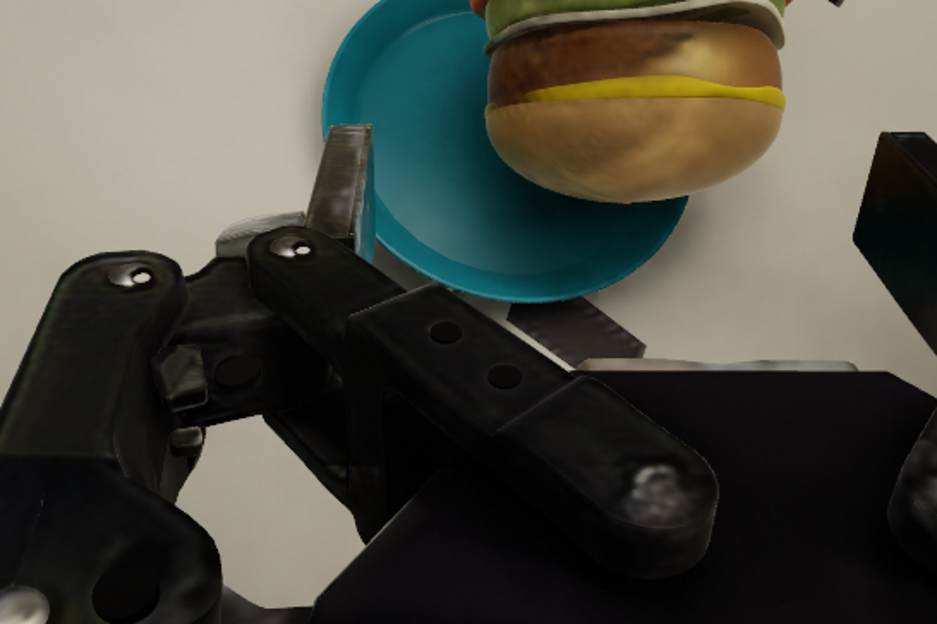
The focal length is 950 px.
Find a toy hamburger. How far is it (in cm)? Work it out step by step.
Pixel: (683, 42)
Edges: (491, 63), (784, 26)
Apparent size = sqrt((784 - 491)^2 + (63 - 26)^2) = 295 px
Real size: about 6.4 cm
Depth = focal length * real size / apparent size = 950 * 6.4 / 295 = 20.6 cm
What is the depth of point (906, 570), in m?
0.08
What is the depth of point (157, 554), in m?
0.08
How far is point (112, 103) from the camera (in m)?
0.24
